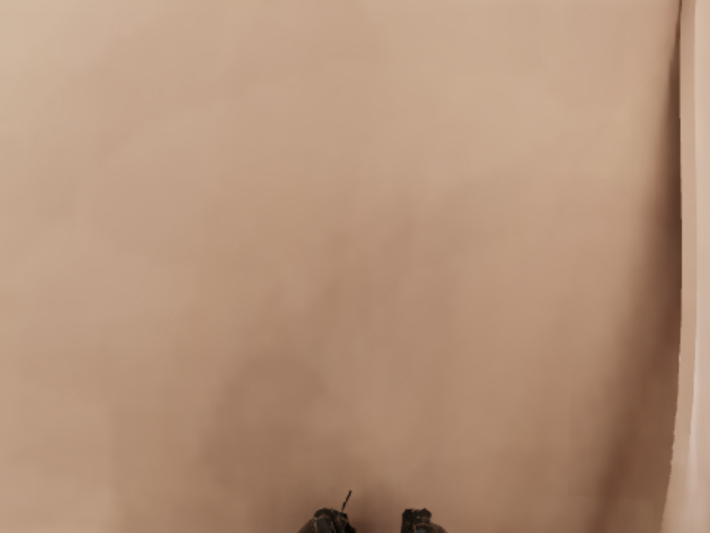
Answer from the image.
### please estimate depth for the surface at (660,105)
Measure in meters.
About 0.107 meters.

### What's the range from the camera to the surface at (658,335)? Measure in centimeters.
About 11.9 centimeters.

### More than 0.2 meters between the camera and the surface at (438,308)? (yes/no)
No.

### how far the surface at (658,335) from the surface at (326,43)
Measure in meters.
About 0.067 meters.

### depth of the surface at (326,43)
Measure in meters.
About 0.083 meters.

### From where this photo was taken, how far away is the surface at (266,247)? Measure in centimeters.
About 8.6 centimeters.

